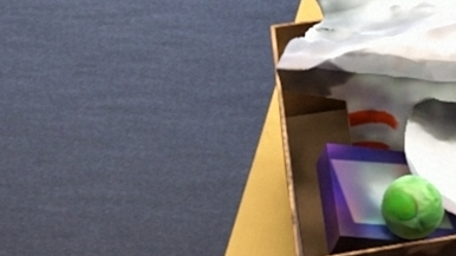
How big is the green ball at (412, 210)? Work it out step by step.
True size ≈ 7.8 cm
Endpoints: (412, 176), (412, 239)
Apparent size = 239 − 176 = 63 px
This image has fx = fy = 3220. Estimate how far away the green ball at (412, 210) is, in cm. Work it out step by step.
Depth = focal length × true size / apparent size = 3220 × 7.8 / 63 = 398.7 cm
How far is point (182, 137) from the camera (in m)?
5.71
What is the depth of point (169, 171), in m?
5.64
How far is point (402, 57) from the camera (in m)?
4.04
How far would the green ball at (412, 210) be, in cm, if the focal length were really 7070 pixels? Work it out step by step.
Depth = focal length × true size / apparent size = 7070 × 7.8 / 63 = 875.3 cm
